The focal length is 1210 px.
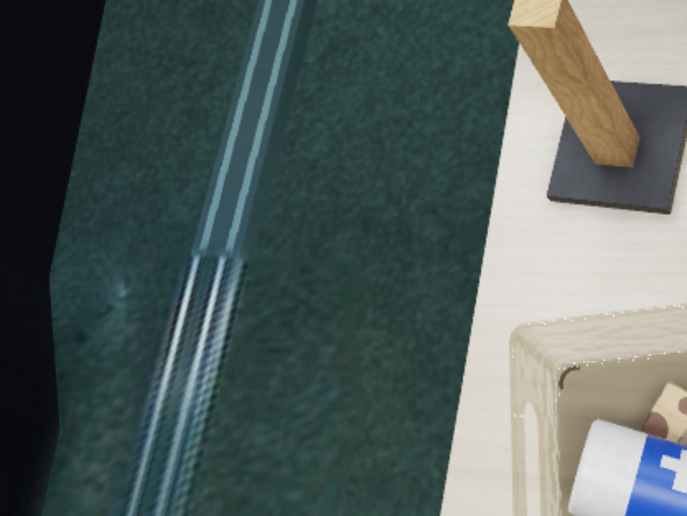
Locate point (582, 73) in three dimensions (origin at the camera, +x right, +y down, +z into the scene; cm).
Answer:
(12.2, -9.4, 60.2)

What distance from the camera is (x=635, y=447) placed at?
587mm

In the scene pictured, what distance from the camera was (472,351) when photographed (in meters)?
0.717

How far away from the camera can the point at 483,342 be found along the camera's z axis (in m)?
0.716

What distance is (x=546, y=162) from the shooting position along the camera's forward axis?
0.738m

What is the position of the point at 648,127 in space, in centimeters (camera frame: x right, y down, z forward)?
(18.3, -7.8, 70.5)

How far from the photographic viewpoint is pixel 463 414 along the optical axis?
70.6 cm

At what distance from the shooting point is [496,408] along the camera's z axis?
699 millimetres

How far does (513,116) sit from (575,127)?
9.5 centimetres

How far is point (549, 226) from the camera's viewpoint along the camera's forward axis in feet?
2.370

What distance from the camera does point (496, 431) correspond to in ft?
2.277
